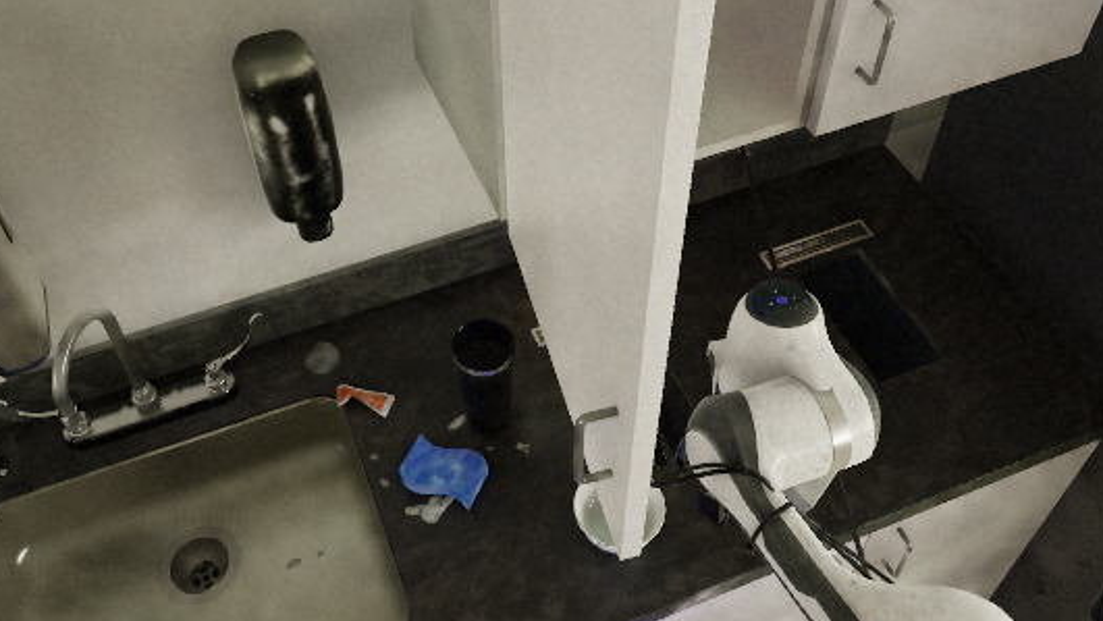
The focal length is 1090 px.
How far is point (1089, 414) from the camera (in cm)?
154.9
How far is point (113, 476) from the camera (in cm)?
158.7
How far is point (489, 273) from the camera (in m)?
1.77
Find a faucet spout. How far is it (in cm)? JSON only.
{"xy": [61, 381], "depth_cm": 134.1}
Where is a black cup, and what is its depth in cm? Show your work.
Location: (485, 372)
Edge pixels: (457, 372), (512, 372)
Apparent span = 512 - 457 = 55 px
Real span ≈ 7.5 cm
Depth = focal length * real span / apparent span = 1090 * 7.5 / 55 = 148.6 cm
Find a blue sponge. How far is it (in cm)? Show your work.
Location: (462, 464)
Edge pixels: (405, 457), (481, 484)
Apparent span = sqrt((481 - 405)^2 + (484 - 457)^2) = 81 px
Real span ≈ 11.5 cm
Depth = focal length * real span / apparent span = 1090 * 11.5 / 81 = 154.8 cm
